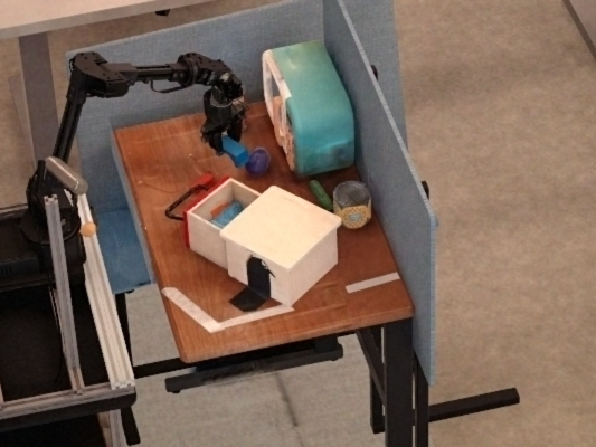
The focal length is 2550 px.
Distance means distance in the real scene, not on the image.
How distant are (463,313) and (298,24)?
830mm

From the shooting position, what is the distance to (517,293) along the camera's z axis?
524.8 cm

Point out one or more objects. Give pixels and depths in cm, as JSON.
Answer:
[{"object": "can", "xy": [353, 199], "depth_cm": 440.4}, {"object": "drawer", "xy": [196, 240], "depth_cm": 437.4}, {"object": "purple toy eggplant", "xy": [256, 162], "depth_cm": 450.6}, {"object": "white box", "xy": [258, 246], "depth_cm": 425.1}, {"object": "green cucumber", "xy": [314, 189], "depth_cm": 448.1}]

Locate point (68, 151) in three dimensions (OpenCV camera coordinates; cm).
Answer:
(-38.1, -12.0, 424.0)

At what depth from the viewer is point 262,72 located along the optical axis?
4708 mm

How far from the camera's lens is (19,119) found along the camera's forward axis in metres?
5.65

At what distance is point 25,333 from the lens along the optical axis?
4304 mm

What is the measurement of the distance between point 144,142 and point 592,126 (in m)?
1.37

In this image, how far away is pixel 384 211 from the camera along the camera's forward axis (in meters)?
4.39

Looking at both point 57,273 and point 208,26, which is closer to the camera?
point 57,273

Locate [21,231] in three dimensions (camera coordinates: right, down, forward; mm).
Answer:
(-468, 14, 4318)

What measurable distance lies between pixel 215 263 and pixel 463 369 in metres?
0.89

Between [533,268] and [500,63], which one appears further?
[500,63]

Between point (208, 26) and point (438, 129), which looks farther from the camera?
point (438, 129)

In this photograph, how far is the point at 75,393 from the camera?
13.662 ft

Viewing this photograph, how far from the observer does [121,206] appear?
476.5 cm

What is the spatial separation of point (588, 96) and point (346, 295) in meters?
1.56

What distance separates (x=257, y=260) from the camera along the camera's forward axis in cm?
426.8
